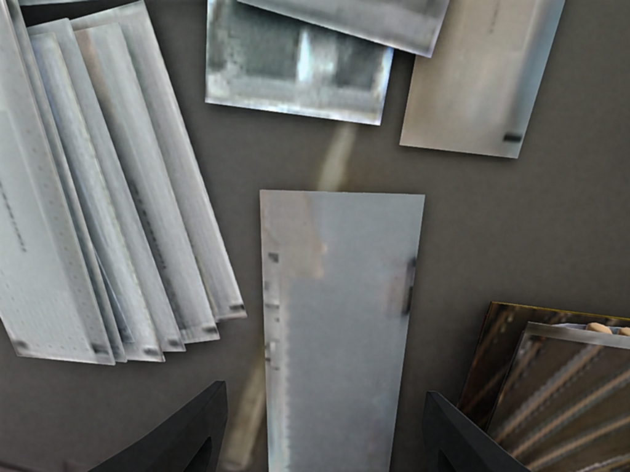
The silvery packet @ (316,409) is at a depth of 12.6 centimetres.
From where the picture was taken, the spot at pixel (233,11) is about 8.5 centimetres away.
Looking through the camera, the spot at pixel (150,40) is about 8.7 centimetres away.
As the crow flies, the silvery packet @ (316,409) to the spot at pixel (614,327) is 9.5 centimetres.
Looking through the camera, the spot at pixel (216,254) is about 10.9 centimetres away.
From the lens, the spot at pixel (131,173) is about 9.5 centimetres away.
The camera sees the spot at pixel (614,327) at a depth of 9.0 centimetres.
